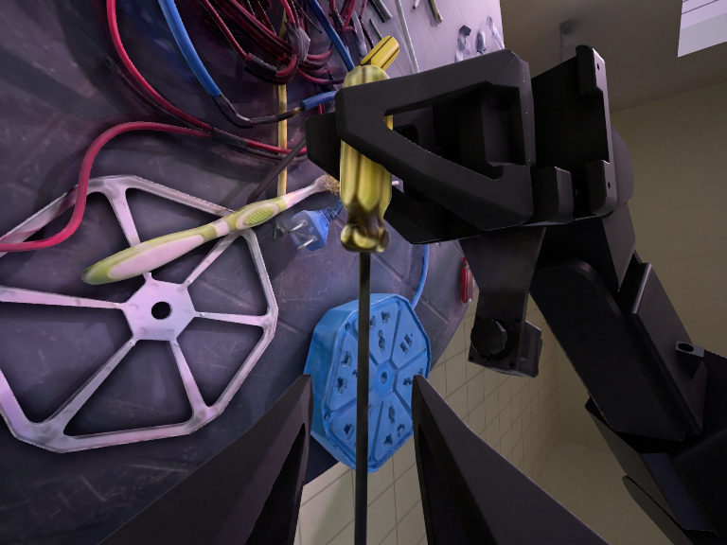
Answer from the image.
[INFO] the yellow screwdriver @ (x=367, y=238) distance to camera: 0.104 m.
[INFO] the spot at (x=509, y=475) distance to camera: 0.058 m.
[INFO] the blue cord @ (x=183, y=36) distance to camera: 0.158 m.
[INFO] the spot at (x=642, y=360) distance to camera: 0.204 m.
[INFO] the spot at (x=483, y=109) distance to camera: 0.125 m.
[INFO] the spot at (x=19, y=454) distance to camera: 0.144 m.
